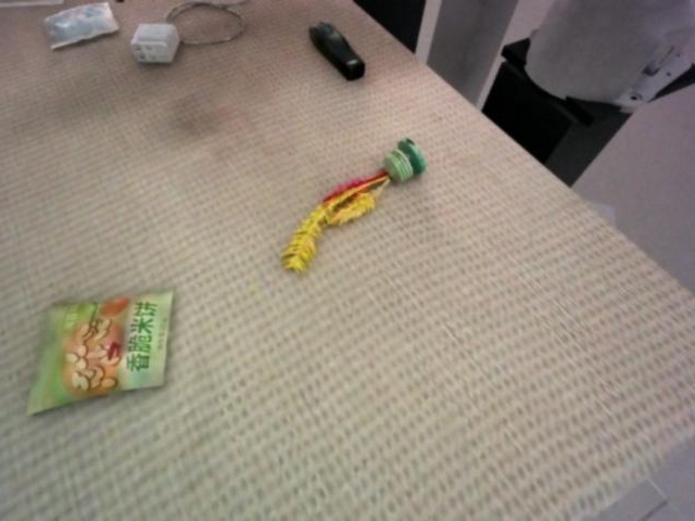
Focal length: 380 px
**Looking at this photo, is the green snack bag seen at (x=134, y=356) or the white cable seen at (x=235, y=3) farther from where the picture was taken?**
the white cable

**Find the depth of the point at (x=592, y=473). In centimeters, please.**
30.1 cm

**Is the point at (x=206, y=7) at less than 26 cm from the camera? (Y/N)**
N

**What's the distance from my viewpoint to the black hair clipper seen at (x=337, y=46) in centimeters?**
52.2 cm

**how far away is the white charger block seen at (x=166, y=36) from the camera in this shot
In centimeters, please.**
51.8 cm

